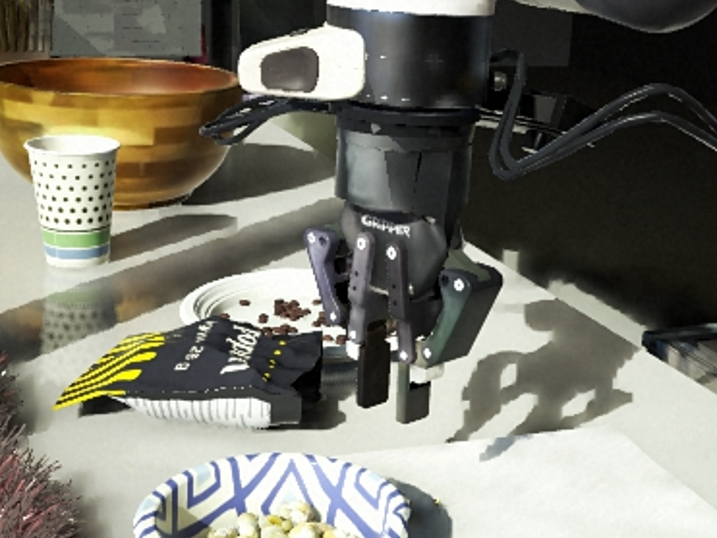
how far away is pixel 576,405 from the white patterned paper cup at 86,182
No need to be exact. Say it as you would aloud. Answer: fifty-three centimetres
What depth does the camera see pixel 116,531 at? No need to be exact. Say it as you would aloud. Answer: sixty-nine centimetres
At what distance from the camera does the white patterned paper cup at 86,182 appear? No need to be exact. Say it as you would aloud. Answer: one hundred fourteen centimetres
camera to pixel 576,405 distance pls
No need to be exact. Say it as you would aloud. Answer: eighty-eight centimetres
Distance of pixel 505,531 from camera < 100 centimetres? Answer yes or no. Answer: yes
